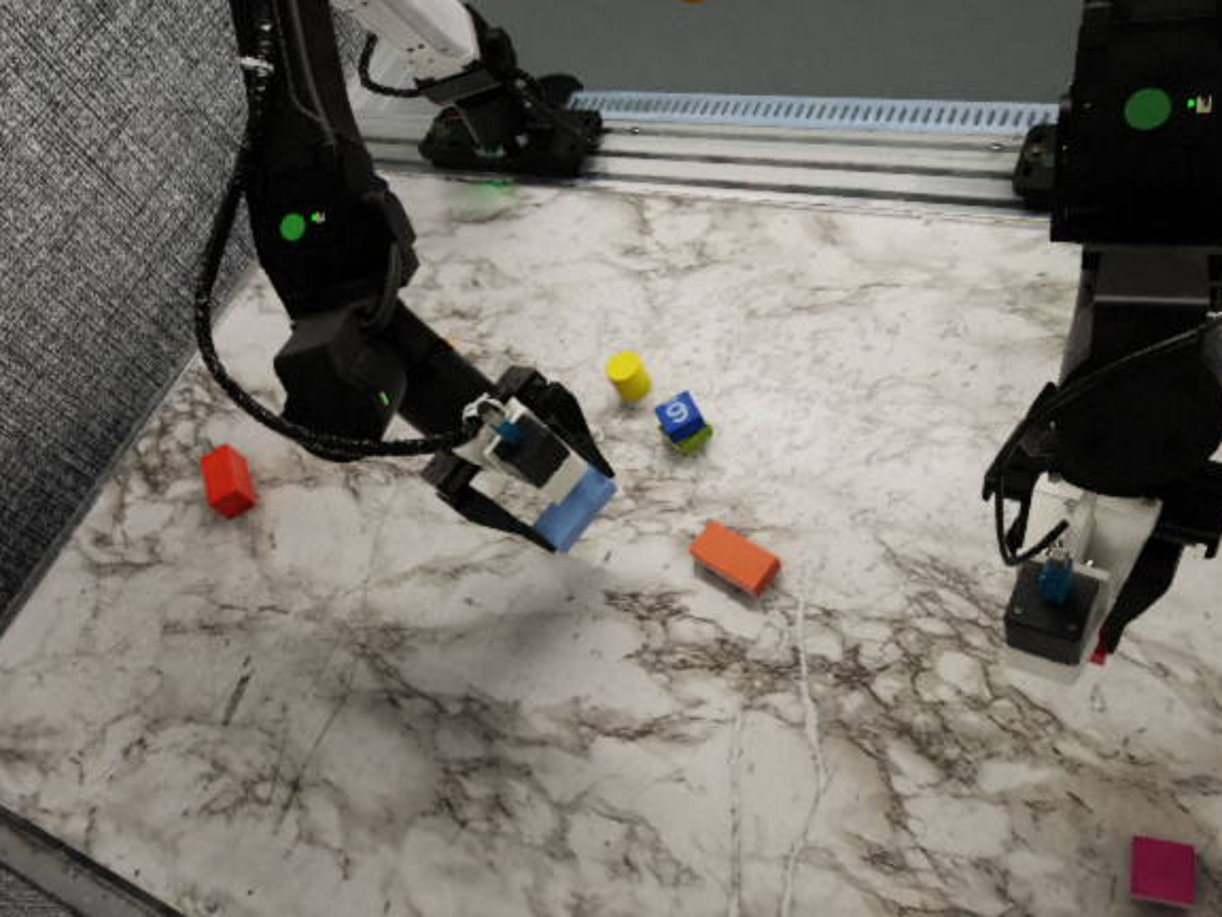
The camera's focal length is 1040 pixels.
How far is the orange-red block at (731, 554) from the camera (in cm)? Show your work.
True span ≈ 6.1 cm
Opposite edges: (700, 536), (772, 580)
Span in the image = √((772 − 700)² + (580 − 536)²) = 84 px
Distance from the camera = focal length × true span ÷ span in the image = 1040 × 6.1 ÷ 84 = 75.5 cm
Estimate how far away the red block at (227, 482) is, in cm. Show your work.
True span ≈ 6.8 cm
Opposite edges: (218, 447), (236, 517)
Span in the image = √((236 − 218)² + (517 − 447)²) = 72 px
Distance from the camera = focal length × true span ÷ span in the image = 1040 × 6.8 ÷ 72 = 98.2 cm
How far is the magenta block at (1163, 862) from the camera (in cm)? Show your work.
True span ≈ 3.2 cm
Opposite edges: (1157, 901), (1168, 840)
Span in the image = √((1168 − 1157)² + (901 − 840)²) = 62 px
Distance from the camera = focal length × true span ÷ span in the image = 1040 × 3.2 ÷ 62 = 53.7 cm
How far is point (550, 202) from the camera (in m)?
1.021
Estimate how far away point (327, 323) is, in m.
0.598
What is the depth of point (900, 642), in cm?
67.9
